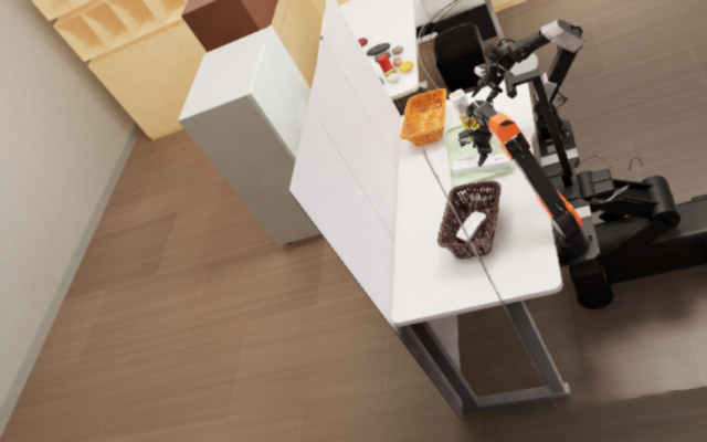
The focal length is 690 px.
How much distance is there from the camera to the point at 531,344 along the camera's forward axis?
8.302 ft

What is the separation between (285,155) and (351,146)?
1180 mm

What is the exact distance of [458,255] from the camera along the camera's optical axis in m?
2.48

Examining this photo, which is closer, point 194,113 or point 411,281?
point 411,281

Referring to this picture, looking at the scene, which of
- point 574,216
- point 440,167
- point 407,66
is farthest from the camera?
point 407,66

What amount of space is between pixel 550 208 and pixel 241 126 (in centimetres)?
179.3

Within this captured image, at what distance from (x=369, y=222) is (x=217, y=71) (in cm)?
167.4

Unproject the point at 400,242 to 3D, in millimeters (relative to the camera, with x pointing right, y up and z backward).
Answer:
(183, -84, -2693)

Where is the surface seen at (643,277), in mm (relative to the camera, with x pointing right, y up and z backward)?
(1200, -235, -2858)

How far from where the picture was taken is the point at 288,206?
392.7 centimetres

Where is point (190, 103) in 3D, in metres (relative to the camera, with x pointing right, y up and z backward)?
(-0.851, 0.615, -3.608)

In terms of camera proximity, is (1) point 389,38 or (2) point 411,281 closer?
(2) point 411,281

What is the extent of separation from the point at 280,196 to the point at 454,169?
4.487 ft

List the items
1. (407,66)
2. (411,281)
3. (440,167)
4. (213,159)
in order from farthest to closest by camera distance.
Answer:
1. (213,159)
2. (407,66)
3. (440,167)
4. (411,281)

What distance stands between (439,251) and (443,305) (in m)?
0.25

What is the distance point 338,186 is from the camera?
231.8 cm

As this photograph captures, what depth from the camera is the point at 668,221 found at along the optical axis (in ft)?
8.53

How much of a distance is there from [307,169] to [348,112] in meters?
0.54

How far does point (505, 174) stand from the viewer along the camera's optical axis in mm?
2685

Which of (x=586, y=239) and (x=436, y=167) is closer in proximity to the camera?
(x=586, y=239)

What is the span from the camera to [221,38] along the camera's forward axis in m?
3.98

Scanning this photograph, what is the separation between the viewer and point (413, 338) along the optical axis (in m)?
2.61

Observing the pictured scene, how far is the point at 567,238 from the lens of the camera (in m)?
2.34
